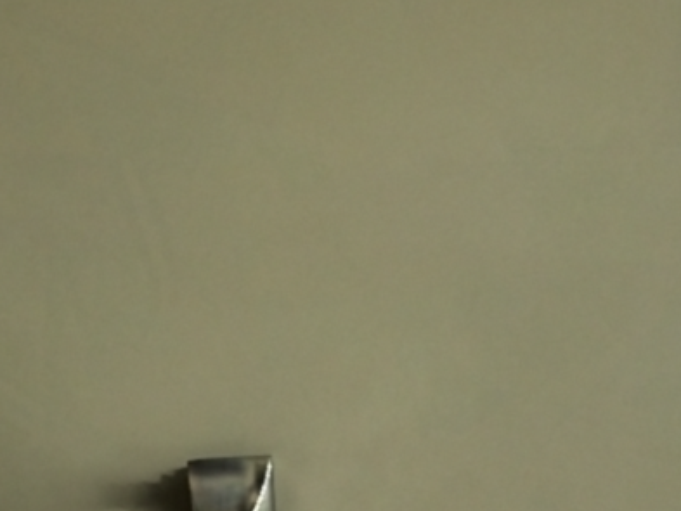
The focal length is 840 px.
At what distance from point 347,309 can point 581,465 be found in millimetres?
44

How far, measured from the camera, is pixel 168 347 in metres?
0.12

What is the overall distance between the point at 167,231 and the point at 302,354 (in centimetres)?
2.6

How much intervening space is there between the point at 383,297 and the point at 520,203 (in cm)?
2.3

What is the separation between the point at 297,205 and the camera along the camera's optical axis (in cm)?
11.8

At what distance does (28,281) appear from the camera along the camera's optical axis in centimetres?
12.0

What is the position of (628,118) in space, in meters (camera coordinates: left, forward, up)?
(-0.039, 0.117, 0.019)

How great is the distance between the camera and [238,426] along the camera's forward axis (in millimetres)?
125

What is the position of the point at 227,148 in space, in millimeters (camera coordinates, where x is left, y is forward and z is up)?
(15, 117, 15)

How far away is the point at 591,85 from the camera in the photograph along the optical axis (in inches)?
4.55

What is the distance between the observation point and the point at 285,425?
125 millimetres

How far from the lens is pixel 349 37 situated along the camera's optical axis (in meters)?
0.11

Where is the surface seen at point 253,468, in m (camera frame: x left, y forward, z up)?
(0.013, 0.125, -0.032)

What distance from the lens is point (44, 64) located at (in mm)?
114

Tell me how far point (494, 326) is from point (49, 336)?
2.54 inches

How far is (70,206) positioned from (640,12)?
8.1cm

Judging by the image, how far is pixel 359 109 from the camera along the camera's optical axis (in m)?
0.12
